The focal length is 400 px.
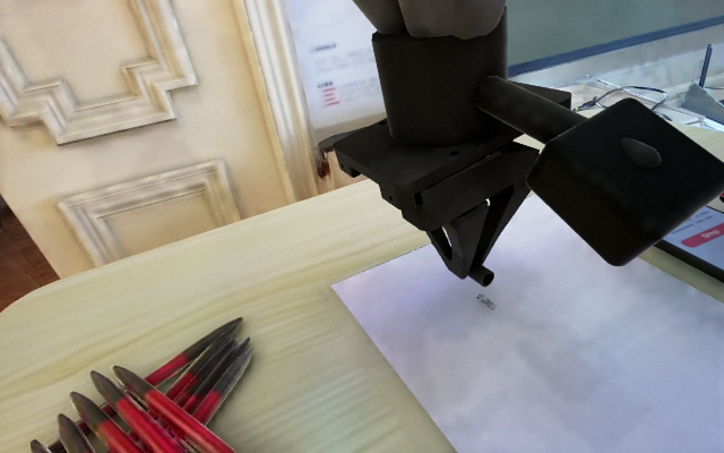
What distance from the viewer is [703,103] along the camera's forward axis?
0.97m

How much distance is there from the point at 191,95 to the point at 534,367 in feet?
2.59

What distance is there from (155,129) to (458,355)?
0.78m

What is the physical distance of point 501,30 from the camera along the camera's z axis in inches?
6.18

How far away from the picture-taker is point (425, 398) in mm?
238

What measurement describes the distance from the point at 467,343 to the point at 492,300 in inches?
1.78

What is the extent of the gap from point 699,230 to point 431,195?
0.28m

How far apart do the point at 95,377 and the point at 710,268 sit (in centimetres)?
43.1

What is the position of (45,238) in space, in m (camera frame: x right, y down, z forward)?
(-0.663, 0.025, 0.840)

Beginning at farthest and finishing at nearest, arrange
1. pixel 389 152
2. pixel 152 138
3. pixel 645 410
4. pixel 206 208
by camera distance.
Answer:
1. pixel 206 208
2. pixel 152 138
3. pixel 645 410
4. pixel 389 152

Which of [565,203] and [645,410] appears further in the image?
[645,410]

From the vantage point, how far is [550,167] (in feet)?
0.41

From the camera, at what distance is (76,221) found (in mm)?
832

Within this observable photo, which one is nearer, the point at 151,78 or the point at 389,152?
the point at 389,152

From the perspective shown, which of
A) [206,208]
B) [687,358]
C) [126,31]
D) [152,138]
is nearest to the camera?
[687,358]

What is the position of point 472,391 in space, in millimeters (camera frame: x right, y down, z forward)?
(65, 98, 237)

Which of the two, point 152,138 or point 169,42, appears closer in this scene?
point 169,42

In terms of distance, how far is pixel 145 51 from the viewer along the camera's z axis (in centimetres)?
73.8

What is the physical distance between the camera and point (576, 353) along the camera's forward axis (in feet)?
0.81

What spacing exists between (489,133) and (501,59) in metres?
0.03

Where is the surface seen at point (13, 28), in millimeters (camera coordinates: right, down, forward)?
(-580, -328, 665)

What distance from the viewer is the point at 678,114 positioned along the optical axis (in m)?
0.80

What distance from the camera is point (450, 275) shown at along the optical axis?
1.063 feet
